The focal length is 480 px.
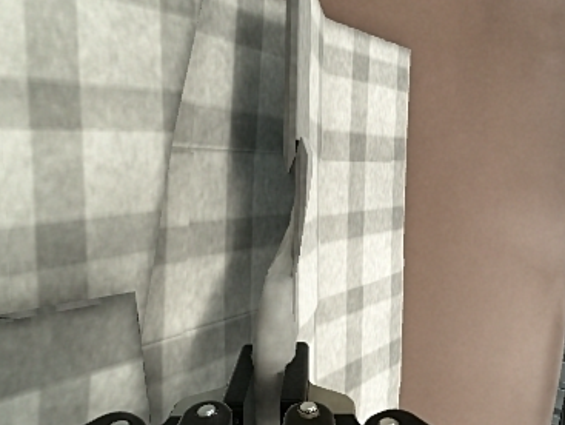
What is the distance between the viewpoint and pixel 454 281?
1.143 feet

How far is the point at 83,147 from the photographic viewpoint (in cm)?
14.6

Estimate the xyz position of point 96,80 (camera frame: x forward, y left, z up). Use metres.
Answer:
(0.145, 0.055, 0.040)

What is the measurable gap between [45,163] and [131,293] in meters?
0.047

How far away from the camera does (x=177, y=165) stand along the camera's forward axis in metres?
0.173

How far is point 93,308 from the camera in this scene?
0.147 metres

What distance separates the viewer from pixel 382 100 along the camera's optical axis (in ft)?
0.810

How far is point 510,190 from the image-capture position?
0.411m

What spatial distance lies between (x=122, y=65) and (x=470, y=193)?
0.930ft

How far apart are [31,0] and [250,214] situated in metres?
0.105

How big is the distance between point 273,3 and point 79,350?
14.6cm

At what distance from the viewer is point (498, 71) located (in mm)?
371

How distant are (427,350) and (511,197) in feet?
0.577

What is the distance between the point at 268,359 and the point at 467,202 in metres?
0.260

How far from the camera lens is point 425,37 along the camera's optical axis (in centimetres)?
28.9

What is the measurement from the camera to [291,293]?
0.506 ft

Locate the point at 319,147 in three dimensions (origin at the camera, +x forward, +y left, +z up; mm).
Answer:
(208, -17, 30)

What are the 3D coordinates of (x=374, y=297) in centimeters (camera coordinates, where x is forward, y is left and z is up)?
(26.0, -5.1, -4.5)
